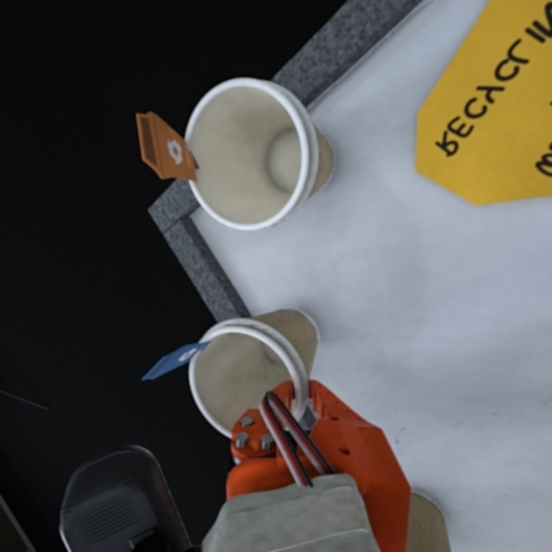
claw alignment to the paper cup near (x=269, y=155): 1 centimeter left, 16 centimeters up
wrist-cam fingertip alignment to the beige paper cup near (x=305, y=332): 2 centimeters right, 2 centimeters up
the beige paper cup near (x=305, y=332) forward separation from the fingertips along the tool axis: 4 centimeters
